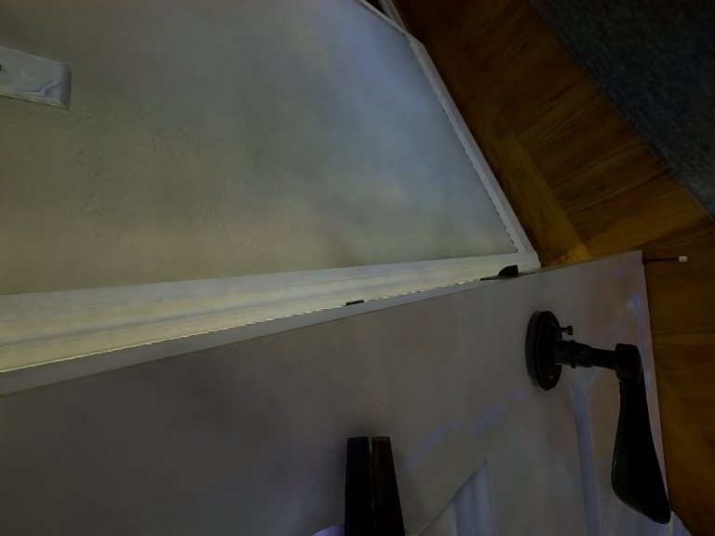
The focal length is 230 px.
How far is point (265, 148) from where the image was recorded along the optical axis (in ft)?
1.470

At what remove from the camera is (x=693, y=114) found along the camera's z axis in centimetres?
63.0

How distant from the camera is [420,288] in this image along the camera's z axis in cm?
50.9

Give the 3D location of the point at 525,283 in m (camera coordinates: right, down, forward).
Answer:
(0.137, 0.013, 0.188)

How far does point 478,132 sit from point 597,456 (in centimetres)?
122.9

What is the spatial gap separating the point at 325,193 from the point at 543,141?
37.73 inches

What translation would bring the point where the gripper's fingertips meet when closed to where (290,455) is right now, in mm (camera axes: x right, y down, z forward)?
(-25, -12, -12)

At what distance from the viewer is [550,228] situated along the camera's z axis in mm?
903

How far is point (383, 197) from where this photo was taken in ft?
1.901

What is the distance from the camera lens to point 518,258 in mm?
832

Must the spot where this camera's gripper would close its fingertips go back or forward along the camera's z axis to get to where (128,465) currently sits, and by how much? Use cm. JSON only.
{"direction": "back", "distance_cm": 3.3}

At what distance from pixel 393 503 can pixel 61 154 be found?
47.5 centimetres

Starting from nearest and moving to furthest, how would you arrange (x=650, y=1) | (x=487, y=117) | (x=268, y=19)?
(x=268, y=19), (x=650, y=1), (x=487, y=117)

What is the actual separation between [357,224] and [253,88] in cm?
36.8

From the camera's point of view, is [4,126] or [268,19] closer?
[4,126]

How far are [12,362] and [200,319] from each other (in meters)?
0.137

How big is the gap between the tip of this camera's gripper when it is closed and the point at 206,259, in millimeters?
325

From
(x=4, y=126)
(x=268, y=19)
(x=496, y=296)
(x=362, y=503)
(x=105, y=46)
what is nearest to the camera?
(x=362, y=503)

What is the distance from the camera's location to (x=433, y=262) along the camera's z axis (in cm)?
55.6

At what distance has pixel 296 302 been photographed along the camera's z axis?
1.143ft

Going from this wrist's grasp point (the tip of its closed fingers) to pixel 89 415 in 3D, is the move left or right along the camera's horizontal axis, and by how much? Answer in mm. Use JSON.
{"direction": "left", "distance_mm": 63}

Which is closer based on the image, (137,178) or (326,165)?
(137,178)

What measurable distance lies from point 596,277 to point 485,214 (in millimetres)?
589

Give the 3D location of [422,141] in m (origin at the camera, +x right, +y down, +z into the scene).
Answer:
(0.232, -0.453, 0.829)

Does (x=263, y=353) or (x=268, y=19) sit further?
(x=268, y=19)

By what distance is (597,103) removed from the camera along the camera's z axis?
2.552ft

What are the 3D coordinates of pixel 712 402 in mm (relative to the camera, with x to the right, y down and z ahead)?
(987, 374, 641)
